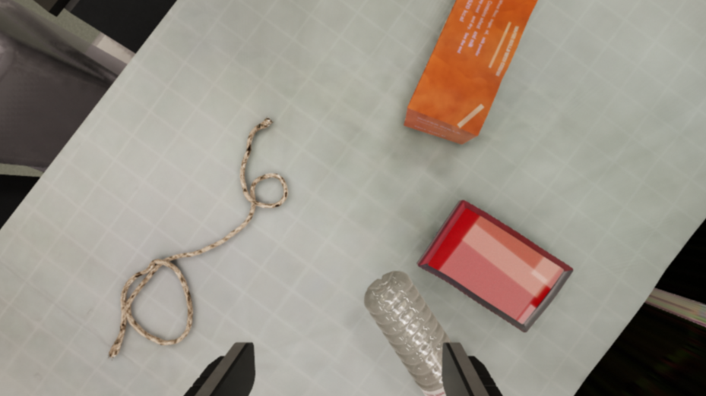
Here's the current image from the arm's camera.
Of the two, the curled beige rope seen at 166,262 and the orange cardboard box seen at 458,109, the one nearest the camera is the orange cardboard box.
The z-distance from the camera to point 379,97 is 323 mm.
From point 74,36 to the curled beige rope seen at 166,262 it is 599 mm.
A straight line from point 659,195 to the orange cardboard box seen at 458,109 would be 288 mm long.
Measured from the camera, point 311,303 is 327 mm away.
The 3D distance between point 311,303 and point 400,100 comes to 282 mm.
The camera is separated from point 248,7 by 334 mm.
